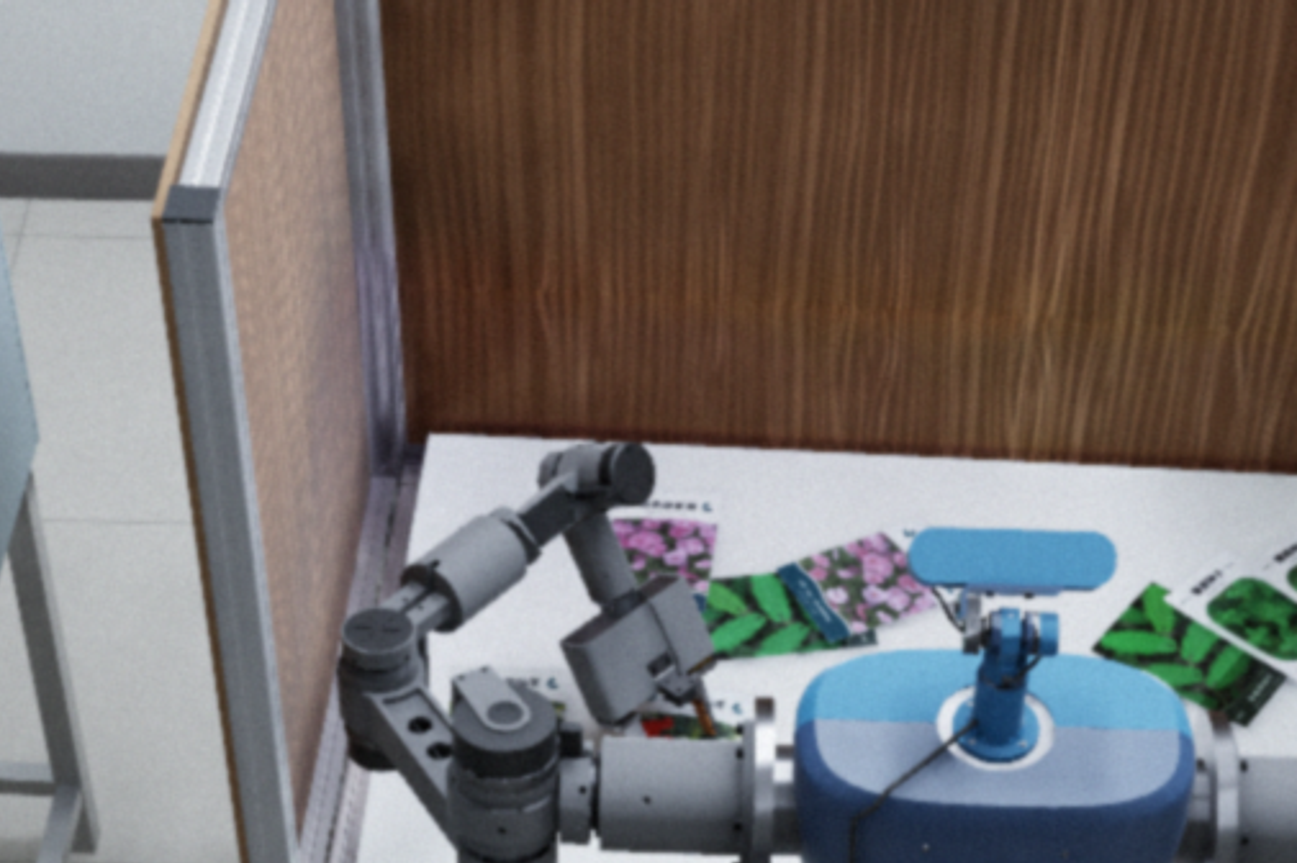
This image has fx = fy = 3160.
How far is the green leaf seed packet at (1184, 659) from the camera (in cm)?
329.2
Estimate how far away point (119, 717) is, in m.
4.121
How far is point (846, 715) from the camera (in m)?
2.490
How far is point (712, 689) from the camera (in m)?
3.126
